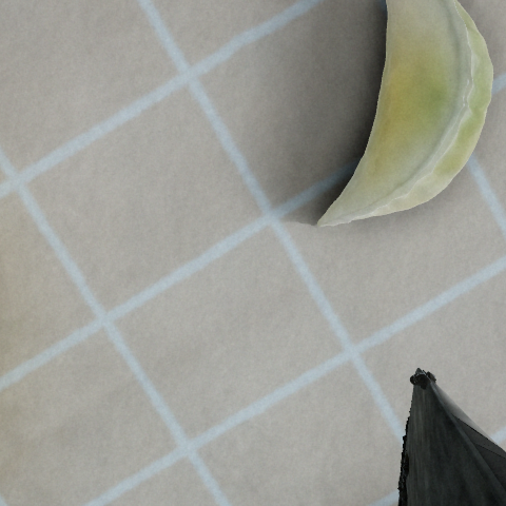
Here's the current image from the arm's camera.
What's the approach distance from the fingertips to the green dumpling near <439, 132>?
Estimated 7.2 centimeters.
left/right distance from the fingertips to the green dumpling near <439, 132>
Around 5.5 centimeters to the right.
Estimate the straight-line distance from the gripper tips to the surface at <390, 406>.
10.9 centimeters away.
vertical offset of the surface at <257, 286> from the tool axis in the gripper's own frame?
Move the gripper 2.6 centimeters down.
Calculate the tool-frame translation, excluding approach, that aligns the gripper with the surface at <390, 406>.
Move the gripper 5.4 centimeters to the right and 5.5 centimeters down.
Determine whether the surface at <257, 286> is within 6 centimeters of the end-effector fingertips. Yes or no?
no
